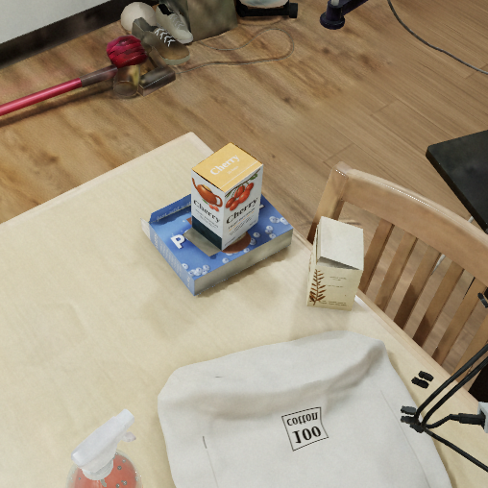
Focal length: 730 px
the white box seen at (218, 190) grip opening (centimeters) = 11.3
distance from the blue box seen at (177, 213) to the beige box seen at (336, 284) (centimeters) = 29.0
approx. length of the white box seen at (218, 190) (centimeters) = 17.5
